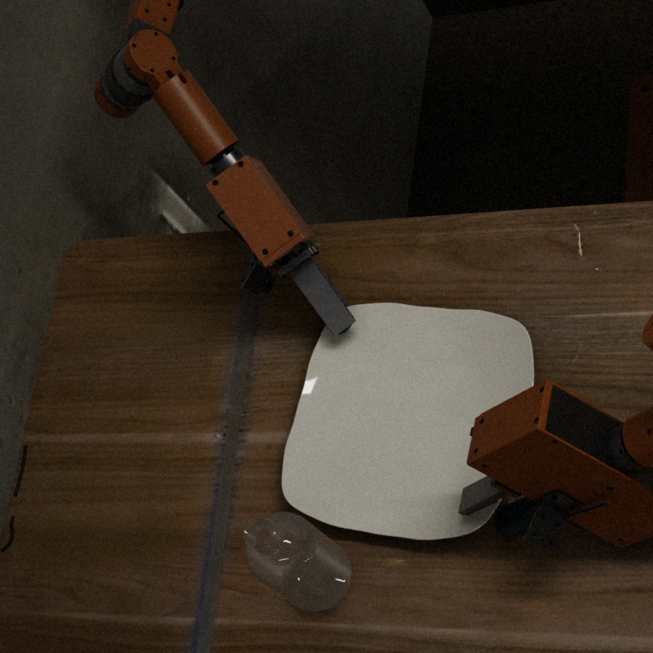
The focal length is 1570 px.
farther from viewpoint the clear bottle near x=268, y=542 vs pixel x=25, y=391 - pixel x=25, y=391
pixel x=150, y=96 camera range - 1.44 m
closest between pixel x=602, y=44 and pixel x=222, y=548 - pixel x=222, y=548
